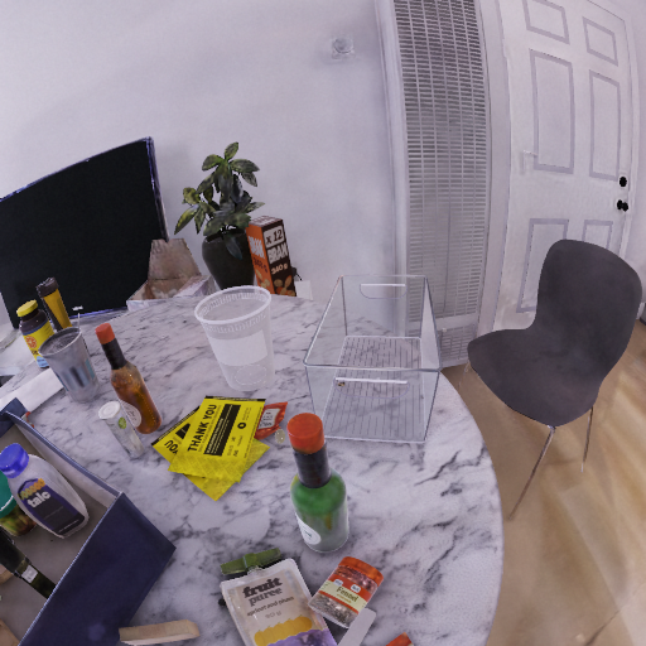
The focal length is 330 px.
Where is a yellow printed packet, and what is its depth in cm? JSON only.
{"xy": [216, 438], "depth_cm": 42.4}
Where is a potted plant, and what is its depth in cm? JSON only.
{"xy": [222, 249], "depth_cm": 89.6}
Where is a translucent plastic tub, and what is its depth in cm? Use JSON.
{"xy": [250, 327], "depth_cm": 45.2}
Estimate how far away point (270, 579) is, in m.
0.25
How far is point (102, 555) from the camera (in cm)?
18.9
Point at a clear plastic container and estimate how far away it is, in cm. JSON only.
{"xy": [403, 375], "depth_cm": 33.6}
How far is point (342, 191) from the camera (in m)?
1.23
